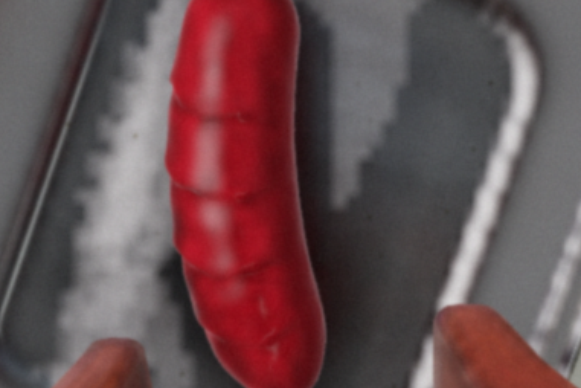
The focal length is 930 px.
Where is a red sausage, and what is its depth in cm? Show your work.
Position in the image: (247, 89)
Edges: (169, 190), (297, 179)
Size in the image = sqrt((297 - 169)**2 + (190 - 179)**2) = 128 px
True size ~ 2.8 cm
Depth = focal length * true size / size in the image = 930 * 2.8 / 128 = 20.3 cm
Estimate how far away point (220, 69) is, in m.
0.193
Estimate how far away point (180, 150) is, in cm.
19.6
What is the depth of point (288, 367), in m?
0.197
